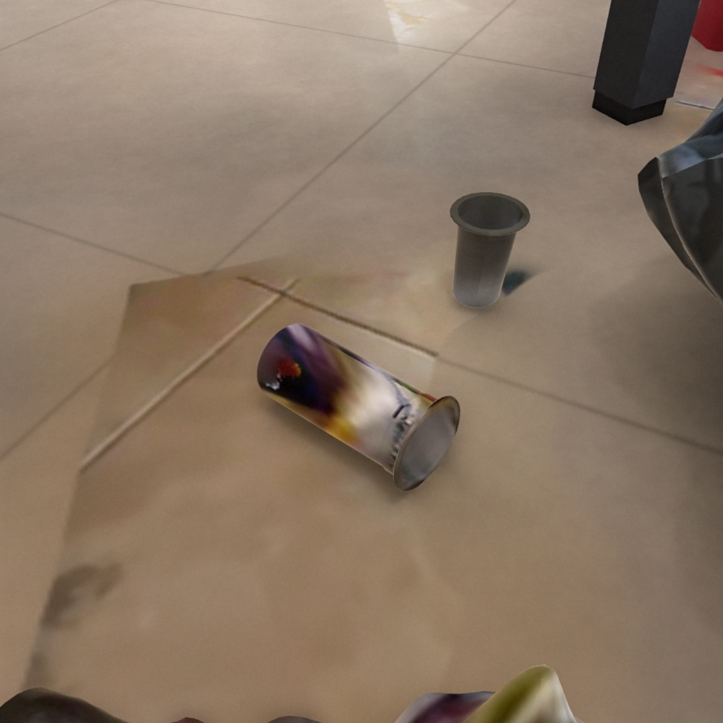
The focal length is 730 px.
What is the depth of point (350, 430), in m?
0.299
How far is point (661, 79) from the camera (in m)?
0.538
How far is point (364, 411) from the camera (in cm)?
29.5
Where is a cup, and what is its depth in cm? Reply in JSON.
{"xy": [392, 413], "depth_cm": 29.0}
